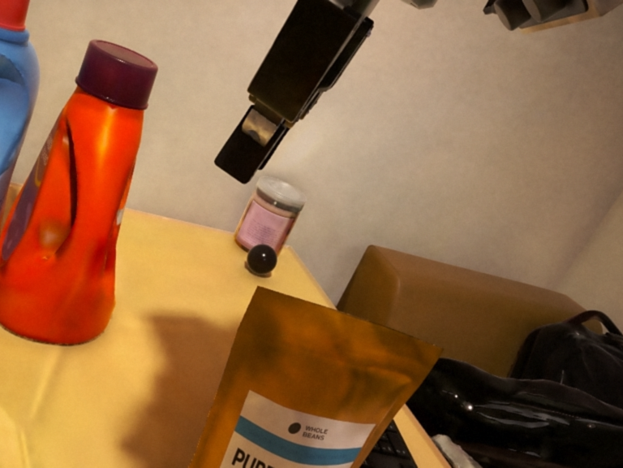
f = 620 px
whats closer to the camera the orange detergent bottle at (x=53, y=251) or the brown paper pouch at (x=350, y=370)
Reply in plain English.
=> That would be the brown paper pouch.
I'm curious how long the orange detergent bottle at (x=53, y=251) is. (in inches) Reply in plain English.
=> 9.7 inches, roughly.
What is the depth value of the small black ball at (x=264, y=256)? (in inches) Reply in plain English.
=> Its depth is about 37.6 inches.
